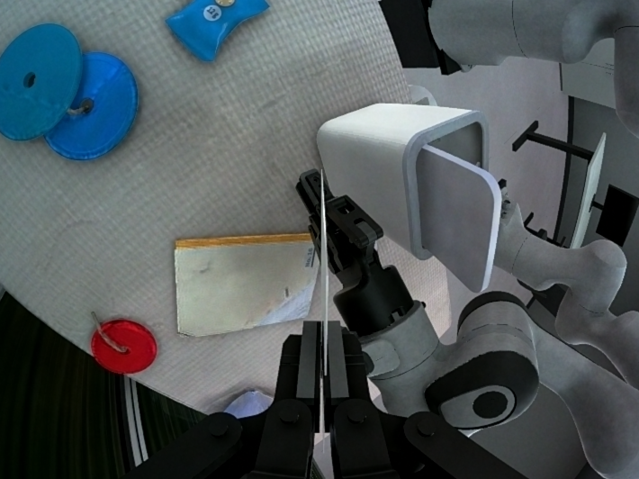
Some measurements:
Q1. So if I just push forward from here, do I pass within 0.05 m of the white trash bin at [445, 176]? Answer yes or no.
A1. No.

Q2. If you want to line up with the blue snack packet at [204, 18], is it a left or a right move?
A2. left

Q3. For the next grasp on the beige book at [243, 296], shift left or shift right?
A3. left

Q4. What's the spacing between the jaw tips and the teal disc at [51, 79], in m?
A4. 0.318

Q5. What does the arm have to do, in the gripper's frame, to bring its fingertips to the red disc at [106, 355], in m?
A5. left 0.294, down 0.181 and forward 0.133

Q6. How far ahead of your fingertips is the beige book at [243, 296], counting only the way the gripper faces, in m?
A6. 0.246

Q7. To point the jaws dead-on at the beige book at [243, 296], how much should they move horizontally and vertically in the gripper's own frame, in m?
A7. left 0.107 and down 0.152

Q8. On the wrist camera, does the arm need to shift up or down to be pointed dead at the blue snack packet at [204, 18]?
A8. up

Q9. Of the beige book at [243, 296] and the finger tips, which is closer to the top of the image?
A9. The beige book at [243, 296].

